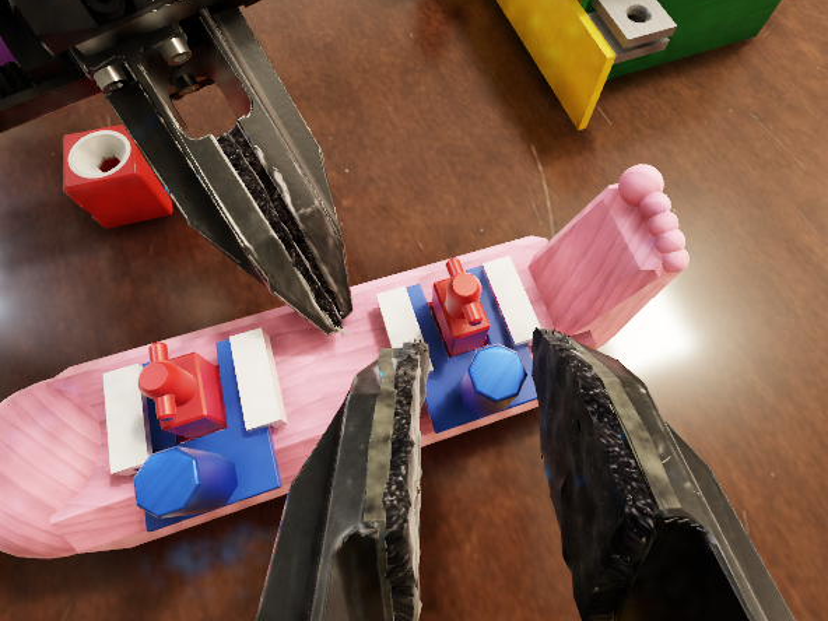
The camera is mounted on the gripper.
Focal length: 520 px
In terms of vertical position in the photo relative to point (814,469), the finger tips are further up.
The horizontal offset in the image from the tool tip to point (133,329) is 112 mm left.
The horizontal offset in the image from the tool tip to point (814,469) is 114 mm right.
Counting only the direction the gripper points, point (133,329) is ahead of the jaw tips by 58 mm.
